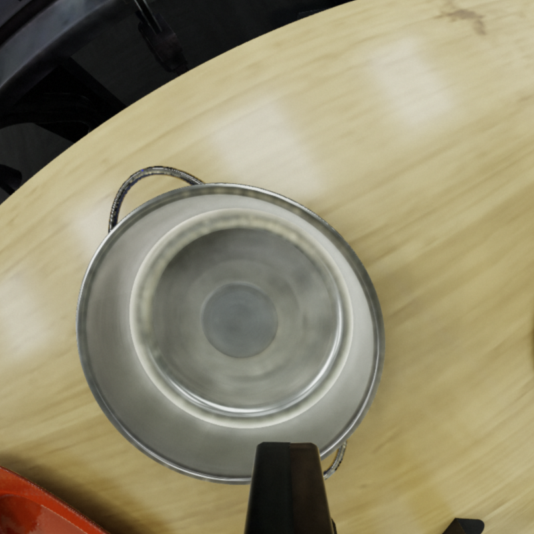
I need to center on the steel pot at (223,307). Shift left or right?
left
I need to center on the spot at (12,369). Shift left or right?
left
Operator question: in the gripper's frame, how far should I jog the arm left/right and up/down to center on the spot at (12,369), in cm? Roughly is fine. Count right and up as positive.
[-19, -4]
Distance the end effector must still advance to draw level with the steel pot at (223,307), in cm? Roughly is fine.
11
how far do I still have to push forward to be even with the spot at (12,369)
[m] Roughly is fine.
0.11
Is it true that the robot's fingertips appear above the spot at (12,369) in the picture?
no
